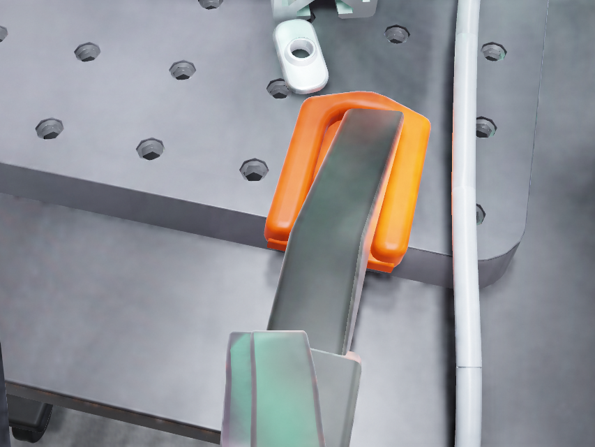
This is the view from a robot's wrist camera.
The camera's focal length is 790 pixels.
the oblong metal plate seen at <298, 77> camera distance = 19.7 cm
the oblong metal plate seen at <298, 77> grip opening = 1.1 cm
